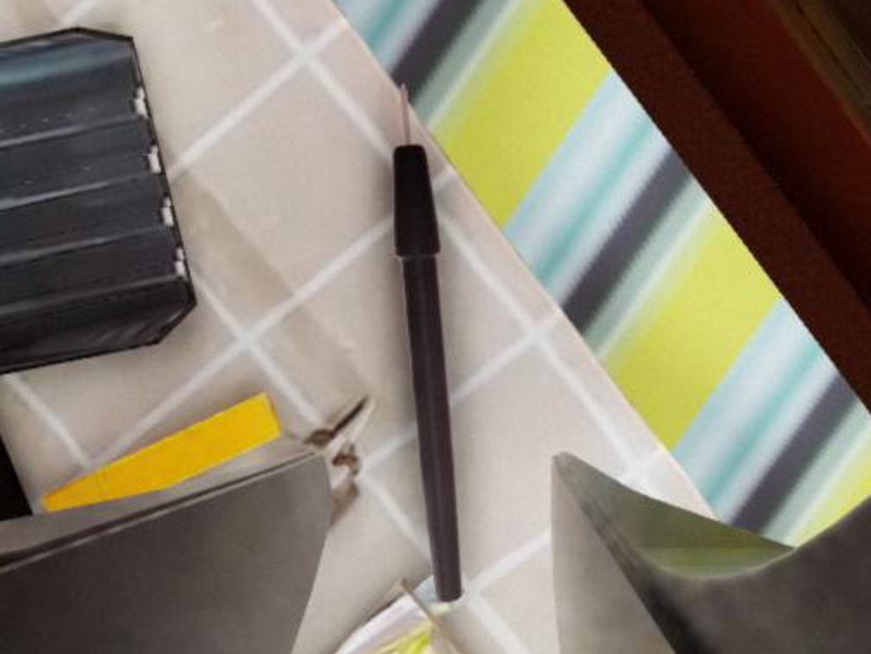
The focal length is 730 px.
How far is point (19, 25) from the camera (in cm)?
15.8
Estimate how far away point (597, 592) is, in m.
0.056
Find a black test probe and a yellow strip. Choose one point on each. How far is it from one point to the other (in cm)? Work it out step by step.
Black test probe: pixel (422, 315), depth ≈ 15.3 cm
Yellow strip: pixel (154, 464), depth ≈ 16.1 cm
Gap in the image plane ≈ 6.9 cm
Depth gap = 16.1 − 15.3 = 0.8 cm
Total distance = √(gap in the image plane² + depth gap²) = √(6.9² + 0.8²) = 6.9 cm
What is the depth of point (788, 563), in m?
0.021
